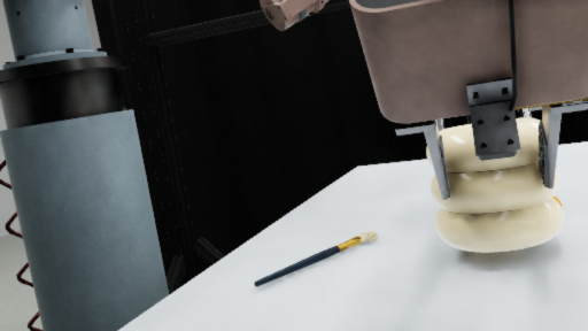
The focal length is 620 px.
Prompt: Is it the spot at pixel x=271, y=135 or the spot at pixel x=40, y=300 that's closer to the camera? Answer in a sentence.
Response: The spot at pixel x=40, y=300 is nearer the lens.

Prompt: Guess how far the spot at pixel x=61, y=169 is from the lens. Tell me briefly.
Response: 78.1 cm from the camera.

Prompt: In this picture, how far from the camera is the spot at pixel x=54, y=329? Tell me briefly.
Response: About 82.0 cm from the camera.

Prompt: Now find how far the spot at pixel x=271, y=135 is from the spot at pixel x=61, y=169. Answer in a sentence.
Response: The distance is about 164.7 cm.

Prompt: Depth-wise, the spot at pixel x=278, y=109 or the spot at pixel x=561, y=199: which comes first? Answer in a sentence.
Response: The closer one is the spot at pixel x=561, y=199.

